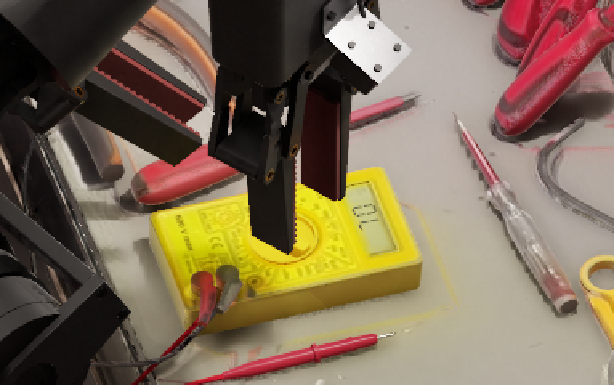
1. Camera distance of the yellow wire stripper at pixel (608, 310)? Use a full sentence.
The depth at the yellow wire stripper at pixel (608, 310) is 221 cm.
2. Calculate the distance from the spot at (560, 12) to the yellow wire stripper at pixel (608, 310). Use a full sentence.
The yellow wire stripper at pixel (608, 310) lies at a distance from the spot at (560, 12) of about 17 cm.
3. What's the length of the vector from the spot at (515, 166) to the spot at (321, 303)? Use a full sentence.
From the spot at (515, 166) to the spot at (321, 303) it is 15 cm.
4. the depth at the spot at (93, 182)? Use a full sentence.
The spot at (93, 182) sits 228 cm from the camera.
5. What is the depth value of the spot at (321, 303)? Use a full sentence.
Relative to the camera, the spot at (321, 303) sits at a depth of 221 cm.
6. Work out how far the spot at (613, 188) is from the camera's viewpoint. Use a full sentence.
Relative to the camera, the spot at (613, 188) sits at a depth of 228 cm.
